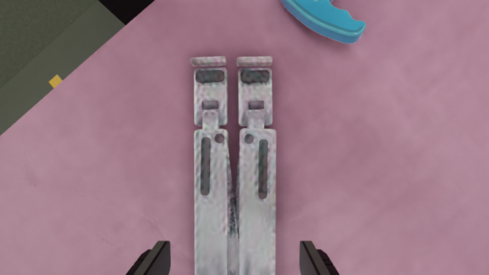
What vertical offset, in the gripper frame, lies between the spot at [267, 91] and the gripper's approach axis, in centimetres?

Up: 11.1 centimeters.

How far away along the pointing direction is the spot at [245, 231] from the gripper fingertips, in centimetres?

Approximately 2.5 centimeters.

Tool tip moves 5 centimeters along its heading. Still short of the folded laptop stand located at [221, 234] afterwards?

No.

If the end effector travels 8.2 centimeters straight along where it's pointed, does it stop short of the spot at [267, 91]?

No.

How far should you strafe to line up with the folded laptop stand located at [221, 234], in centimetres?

Left: 1.2 centimeters.

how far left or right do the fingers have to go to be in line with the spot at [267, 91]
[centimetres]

Right: 2.5 centimeters.

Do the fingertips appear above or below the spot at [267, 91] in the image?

Below.

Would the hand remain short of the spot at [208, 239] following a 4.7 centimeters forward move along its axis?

No.

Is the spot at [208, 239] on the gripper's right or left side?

Left.

